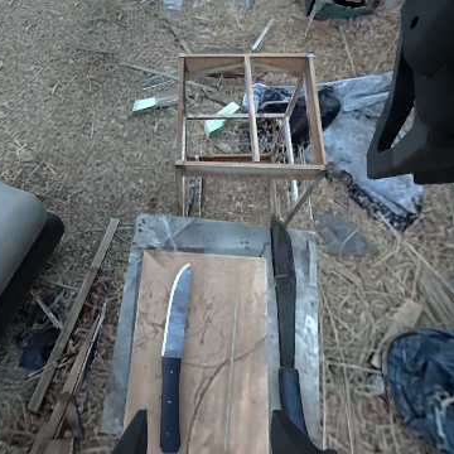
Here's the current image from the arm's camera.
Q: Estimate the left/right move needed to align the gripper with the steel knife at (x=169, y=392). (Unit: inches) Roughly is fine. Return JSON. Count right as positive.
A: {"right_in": -1}
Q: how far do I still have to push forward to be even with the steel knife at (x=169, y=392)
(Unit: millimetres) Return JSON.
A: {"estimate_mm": 261}
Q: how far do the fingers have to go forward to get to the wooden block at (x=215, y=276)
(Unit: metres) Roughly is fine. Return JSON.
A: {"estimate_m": 0.36}
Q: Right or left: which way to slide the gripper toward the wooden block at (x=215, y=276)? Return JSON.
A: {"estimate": "right"}
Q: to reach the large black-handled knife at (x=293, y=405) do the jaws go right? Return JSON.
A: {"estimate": true}
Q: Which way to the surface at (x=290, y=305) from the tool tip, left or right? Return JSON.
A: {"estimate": "right"}
